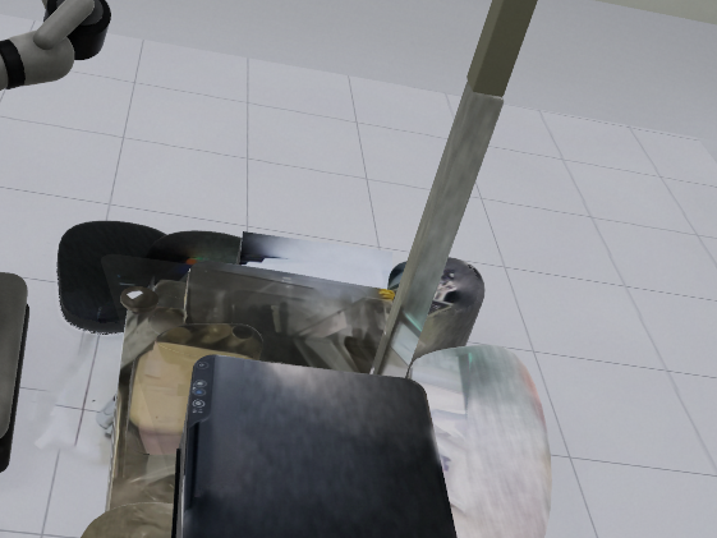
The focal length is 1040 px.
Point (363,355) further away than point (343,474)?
yes
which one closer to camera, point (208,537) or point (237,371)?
Going with point (208,537).
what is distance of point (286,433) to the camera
Roughly 4.5 feet from the viewpoint.
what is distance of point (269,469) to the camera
4.3 feet or so.
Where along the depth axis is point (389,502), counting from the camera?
That's 4.3 feet.
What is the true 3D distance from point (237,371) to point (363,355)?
Approximately 2.9 feet.
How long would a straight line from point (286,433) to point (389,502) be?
Approximately 0.5 feet.
